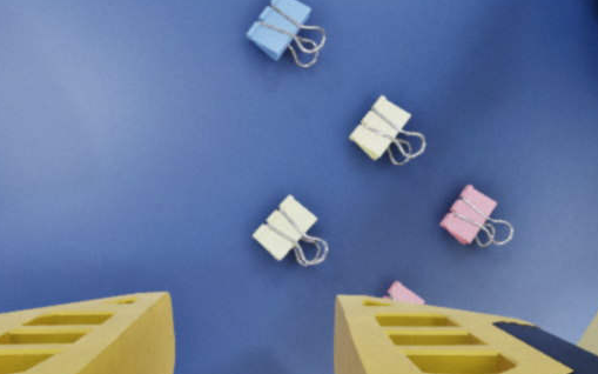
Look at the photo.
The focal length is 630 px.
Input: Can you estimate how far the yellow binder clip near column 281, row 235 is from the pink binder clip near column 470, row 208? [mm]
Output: Approx. 60 mm
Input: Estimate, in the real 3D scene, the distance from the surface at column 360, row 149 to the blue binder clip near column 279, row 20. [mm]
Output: Approx. 42 mm
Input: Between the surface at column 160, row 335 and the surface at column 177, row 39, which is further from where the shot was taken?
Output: The surface at column 177, row 39
